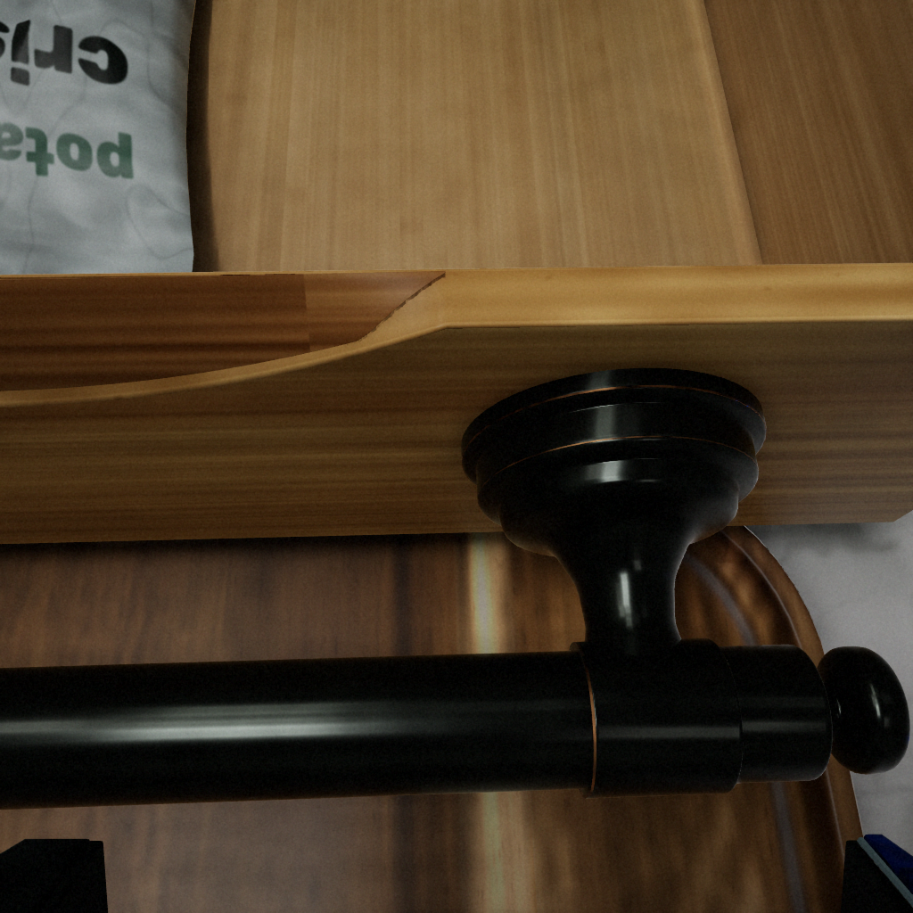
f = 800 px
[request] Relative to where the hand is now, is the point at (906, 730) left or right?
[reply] right
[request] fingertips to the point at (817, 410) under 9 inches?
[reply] yes
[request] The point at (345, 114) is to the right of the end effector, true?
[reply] no
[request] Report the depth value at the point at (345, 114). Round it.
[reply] 9 inches
